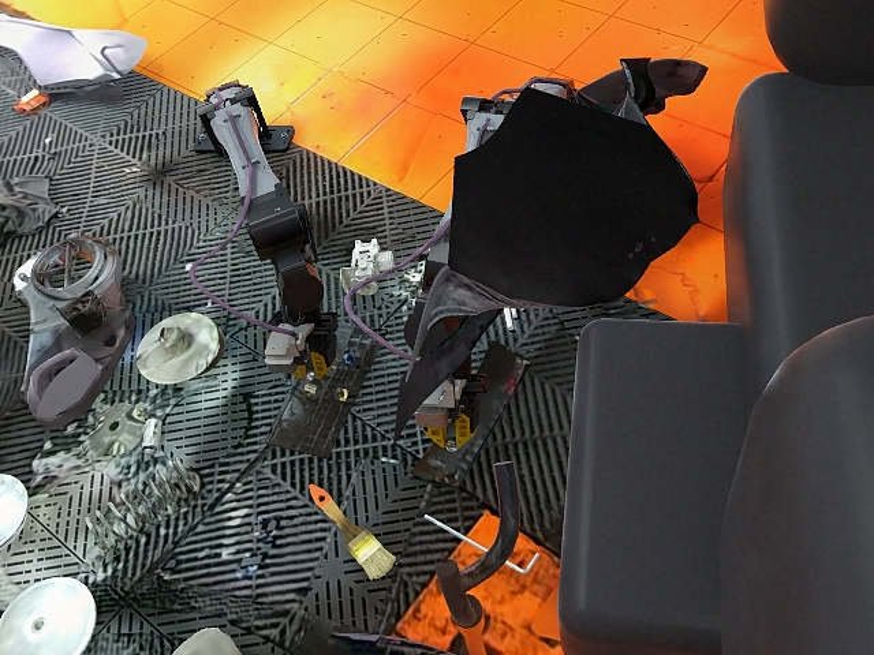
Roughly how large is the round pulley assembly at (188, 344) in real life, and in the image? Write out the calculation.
True size ≈ 14.3 cm
Opposite edges: (136, 362), (223, 333)
Size in pixels = √((223 − 136)² + (362 − 333)²) = 92 px
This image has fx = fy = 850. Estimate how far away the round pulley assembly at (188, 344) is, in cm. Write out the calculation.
Distance = focal length × true size ÷ size in pixels = 850 × 14.3 ÷ 92 = 132.1 cm
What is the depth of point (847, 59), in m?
0.808
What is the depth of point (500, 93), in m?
1.248
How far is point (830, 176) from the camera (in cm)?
78.0
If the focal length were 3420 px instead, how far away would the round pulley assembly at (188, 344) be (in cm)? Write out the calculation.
Distance = focal length × true size ÷ size in pixels = 3420 × 14.3 ÷ 92 = 531.6 cm
